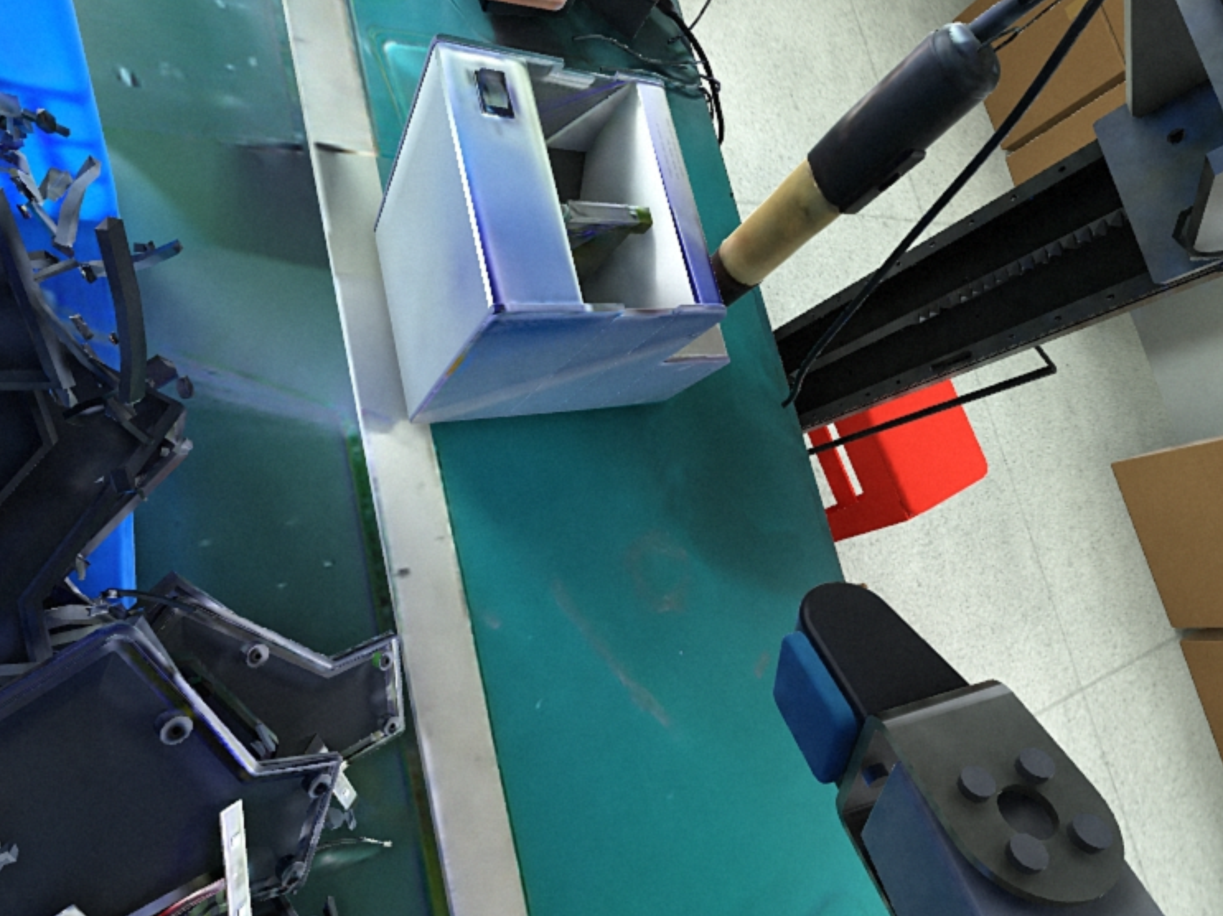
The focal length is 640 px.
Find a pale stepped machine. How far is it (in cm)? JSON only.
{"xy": [511, 191], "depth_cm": 26.8}
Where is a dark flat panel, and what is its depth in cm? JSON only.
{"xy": [9, 783], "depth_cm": 18.5}
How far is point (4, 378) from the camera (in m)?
0.173
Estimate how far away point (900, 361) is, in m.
0.744
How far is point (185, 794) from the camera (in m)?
0.223
